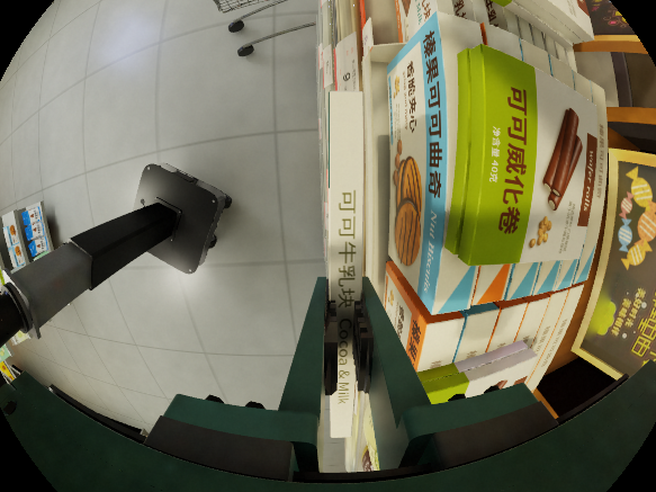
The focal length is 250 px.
### The biscuit box at (x=434, y=135) — depth?
11 cm

### please estimate depth for point (x=236, y=47)
114 cm

### How far is it from the biscuit box at (x=434, y=135) over to point (x=474, y=135)?
3 cm

### point (x=99, y=227) vs point (x=459, y=352), which is further away
Point (x=99, y=227)

### For this image, determine the depth of point (x=251, y=66).
119 cm

### point (x=529, y=70) vs point (x=393, y=24), which is further away
Point (x=393, y=24)

### Where along the depth axis is point (x=474, y=135), counting from the camera?
9 cm

